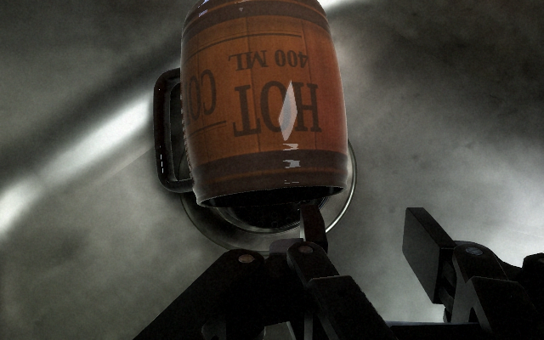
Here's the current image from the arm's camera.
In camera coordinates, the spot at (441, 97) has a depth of 0.280 metres.
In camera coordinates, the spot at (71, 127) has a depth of 0.257 metres.
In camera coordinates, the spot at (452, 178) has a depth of 0.252 metres.
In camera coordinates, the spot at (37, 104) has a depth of 0.239 metres.
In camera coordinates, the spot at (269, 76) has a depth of 0.188 metres.
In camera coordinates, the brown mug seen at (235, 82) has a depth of 0.189 metres.
